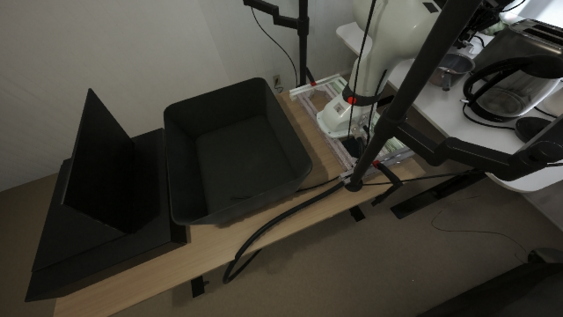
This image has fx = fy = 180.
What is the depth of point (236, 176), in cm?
66.5
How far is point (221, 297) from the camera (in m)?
1.10
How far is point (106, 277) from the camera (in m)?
0.52
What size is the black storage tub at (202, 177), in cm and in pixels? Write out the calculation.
Actual size ≈ 39.3 cm
Edges: (168, 172), (295, 132)
Size in pixels = √((295 - 168)² + (172 - 132)²) = 133 px
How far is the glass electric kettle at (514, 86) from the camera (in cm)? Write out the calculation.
Actual size ≈ 20.5 cm
Edges: (501, 59), (527, 111)
Size in pixels = √((527 - 501)² + (111 - 59)²) = 58 px
Distance from the camera = focal length · actual size / size in pixels = 180 · 20.5 / 58 = 63.6 cm
